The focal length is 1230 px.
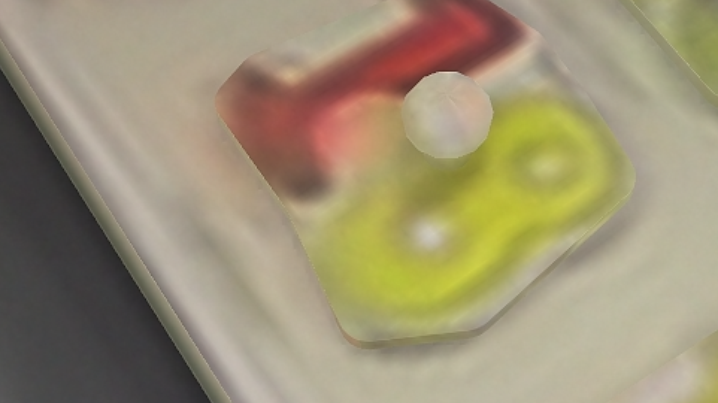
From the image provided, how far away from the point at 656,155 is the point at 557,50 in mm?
19

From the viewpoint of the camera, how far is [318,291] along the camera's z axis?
0.459 ft

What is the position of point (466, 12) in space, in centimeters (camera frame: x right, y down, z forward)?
(1.4, -2.4, 15.4)

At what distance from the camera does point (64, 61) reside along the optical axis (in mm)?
157

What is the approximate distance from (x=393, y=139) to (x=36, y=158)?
1.87 inches

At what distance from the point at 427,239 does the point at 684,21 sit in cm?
4.4

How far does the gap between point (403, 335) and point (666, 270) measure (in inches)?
1.22

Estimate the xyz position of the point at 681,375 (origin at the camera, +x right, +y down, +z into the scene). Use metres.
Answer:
(0.034, 0.019, 0.130)

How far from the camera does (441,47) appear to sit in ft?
0.50

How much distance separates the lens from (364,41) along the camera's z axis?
153mm

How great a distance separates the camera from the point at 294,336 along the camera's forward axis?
0.14 m

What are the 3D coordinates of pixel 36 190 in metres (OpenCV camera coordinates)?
(-0.040, -0.001, 0.159)

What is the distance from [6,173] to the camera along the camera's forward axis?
160 millimetres

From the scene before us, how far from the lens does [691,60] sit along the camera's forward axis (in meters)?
0.15

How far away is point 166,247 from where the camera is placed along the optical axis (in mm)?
144

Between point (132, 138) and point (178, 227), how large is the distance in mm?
14

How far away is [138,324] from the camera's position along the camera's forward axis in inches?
5.86
